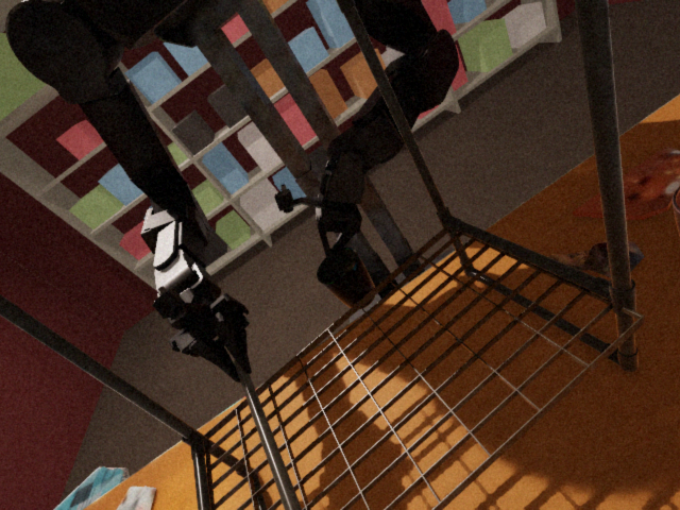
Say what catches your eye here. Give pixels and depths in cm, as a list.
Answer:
- dark grey bar (258, 420): 39.5 cm

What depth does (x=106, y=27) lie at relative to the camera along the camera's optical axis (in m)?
0.495

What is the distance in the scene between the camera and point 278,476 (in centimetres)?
33.3

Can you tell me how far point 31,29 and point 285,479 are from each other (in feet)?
2.153

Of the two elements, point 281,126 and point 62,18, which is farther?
point 281,126

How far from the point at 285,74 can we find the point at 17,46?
1.279 feet

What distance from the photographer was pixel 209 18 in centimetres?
60.2

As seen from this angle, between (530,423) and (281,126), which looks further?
(281,126)

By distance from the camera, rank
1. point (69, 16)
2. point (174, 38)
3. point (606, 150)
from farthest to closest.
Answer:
point (174, 38) → point (69, 16) → point (606, 150)

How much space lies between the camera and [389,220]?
87.2 centimetres

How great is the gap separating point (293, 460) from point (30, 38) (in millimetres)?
661

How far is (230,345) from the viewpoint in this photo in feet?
1.534

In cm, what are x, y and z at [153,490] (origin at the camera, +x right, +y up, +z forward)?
(-34.9, -44.1, 65.7)

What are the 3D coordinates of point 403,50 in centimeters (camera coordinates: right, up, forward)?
(11.9, 38.4, 65.3)

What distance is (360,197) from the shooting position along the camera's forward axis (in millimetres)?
543

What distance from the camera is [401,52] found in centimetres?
65.6

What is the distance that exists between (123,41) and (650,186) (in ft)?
2.730

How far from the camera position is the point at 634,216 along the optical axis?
519 millimetres
